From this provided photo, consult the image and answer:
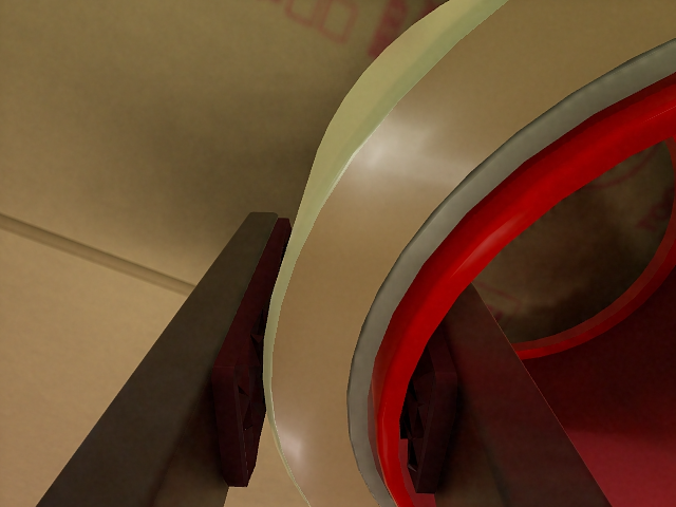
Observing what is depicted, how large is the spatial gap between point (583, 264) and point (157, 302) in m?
0.121

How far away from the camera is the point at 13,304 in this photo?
0.117m

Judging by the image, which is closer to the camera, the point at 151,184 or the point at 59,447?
the point at 151,184

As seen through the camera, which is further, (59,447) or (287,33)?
(59,447)

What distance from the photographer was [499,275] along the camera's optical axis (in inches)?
4.30

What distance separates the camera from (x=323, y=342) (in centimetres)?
4.1

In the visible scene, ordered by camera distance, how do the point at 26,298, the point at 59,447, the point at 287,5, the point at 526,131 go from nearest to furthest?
the point at 526,131 → the point at 287,5 → the point at 26,298 → the point at 59,447

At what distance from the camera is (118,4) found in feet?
0.273

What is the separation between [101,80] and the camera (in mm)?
90

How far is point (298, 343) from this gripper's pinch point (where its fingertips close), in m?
0.035

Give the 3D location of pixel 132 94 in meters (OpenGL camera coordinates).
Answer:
(-0.047, 0.037, -0.091)

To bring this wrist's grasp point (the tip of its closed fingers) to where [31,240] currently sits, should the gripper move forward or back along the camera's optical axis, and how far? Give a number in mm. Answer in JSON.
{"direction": "forward", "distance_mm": 34}

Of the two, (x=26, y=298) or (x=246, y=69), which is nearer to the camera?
(x=246, y=69)

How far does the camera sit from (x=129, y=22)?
85 millimetres

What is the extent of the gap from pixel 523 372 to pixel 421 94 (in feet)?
0.084

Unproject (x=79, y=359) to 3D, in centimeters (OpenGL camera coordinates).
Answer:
(-8.3, -3.4, -12.6)

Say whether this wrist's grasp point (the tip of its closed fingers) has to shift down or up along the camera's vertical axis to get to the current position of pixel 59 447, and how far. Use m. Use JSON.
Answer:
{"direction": "down", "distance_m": 0.070}

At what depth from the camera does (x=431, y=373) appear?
0.037 metres

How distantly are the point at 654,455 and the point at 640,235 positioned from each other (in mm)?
56

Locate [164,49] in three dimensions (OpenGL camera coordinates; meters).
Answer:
(-0.038, 0.045, -0.087)

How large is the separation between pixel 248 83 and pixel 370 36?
0.094ft

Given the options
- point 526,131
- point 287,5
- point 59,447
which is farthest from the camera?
point 59,447

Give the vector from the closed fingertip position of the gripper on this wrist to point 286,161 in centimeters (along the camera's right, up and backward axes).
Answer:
(-1.3, 2.4, -2.2)

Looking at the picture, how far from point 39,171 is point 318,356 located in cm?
9.9

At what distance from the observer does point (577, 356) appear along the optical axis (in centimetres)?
9.6

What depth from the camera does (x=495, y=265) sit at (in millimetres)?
108
